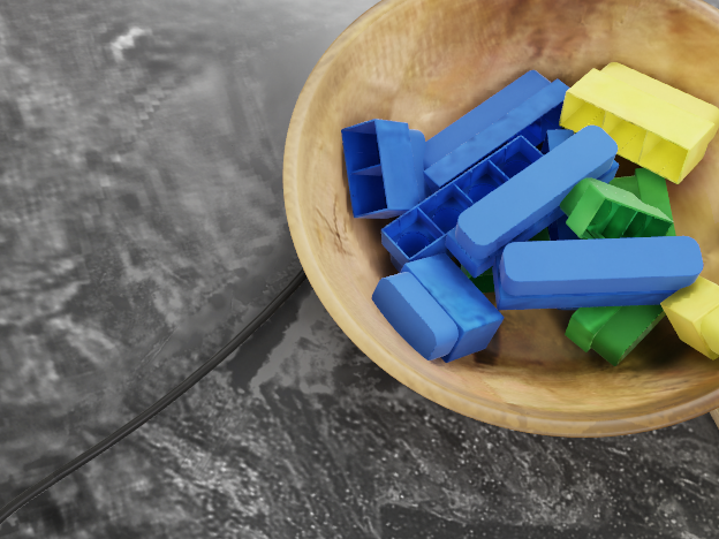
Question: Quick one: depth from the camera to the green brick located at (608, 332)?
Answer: 69.7 centimeters

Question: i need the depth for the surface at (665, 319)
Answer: 72.7 centimeters

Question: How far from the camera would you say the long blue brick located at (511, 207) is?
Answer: 69.0 centimeters

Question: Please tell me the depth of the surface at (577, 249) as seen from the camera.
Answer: 67.7 centimeters

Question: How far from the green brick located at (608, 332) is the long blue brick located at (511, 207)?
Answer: 10.2 centimeters

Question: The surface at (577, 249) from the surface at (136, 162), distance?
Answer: 33.2 centimeters

